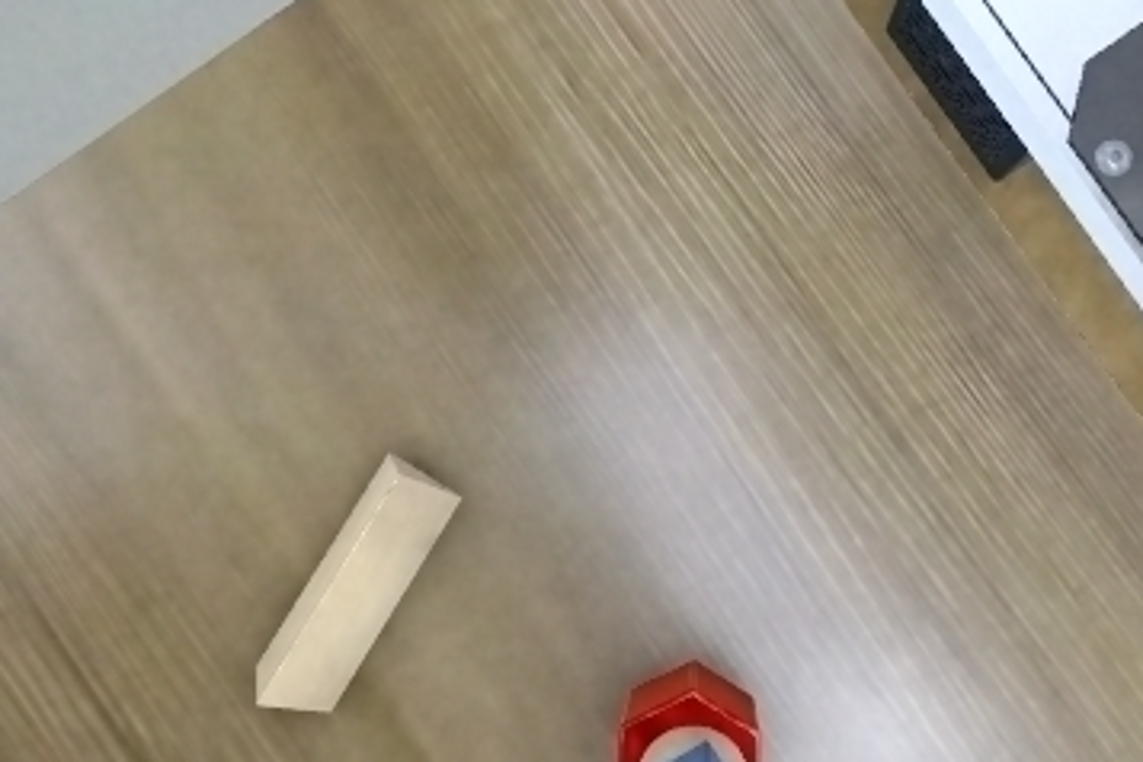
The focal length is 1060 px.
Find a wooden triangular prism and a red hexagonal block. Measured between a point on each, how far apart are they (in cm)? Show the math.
Wooden triangular prism: pixel (366, 545), depth ≈ 29.9 cm
Red hexagonal block: pixel (673, 699), depth ≈ 27.7 cm
Gap across the image ≈ 9.5 cm
Depth gap = 29.9 − 27.7 = 2.2 cm
Total distance = √(gap across the image² + depth gap²) = √(9.5² + 2.2²) = 9.8 cm
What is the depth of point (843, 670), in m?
0.316
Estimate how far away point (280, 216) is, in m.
0.324
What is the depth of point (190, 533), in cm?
32.1
